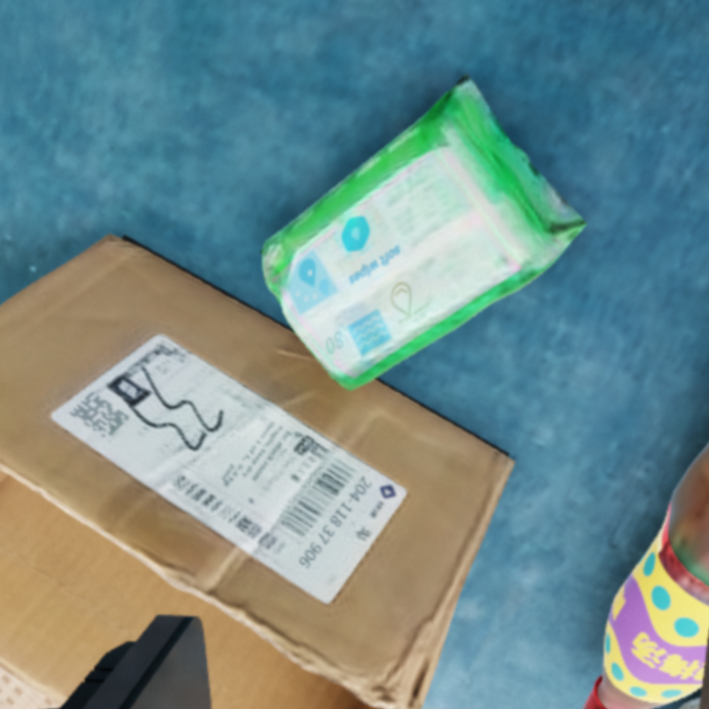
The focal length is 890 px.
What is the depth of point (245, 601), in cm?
31.3
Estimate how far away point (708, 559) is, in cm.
35.5
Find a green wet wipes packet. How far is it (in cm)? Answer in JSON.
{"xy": [408, 226], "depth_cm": 33.4}
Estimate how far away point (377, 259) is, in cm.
34.6
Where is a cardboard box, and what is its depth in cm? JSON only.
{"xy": [44, 413], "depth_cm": 32.7}
